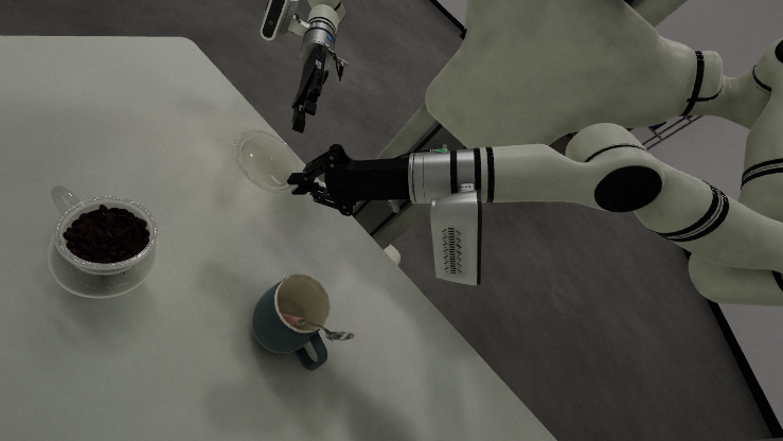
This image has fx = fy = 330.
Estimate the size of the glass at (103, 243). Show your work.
Actual span ~ 11.4 cm
Edge pixels: (100, 297), (106, 196)
Span in the image = sqrt((106 - 100)**2 + (297 - 196)**2) = 101 px
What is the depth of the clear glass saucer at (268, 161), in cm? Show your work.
Actual span ~ 9.2 cm
Edge pixels: (236, 137), (297, 186)
Span in the image = sqrt((297 - 236)**2 + (186 - 137)**2) = 78 px
Distance from the camera = focal length * actual span / span in the image = 330 * 9.2 / 78 = 38.9 cm
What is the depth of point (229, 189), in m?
0.578
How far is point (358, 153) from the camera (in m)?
2.223
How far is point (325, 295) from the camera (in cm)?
45.0
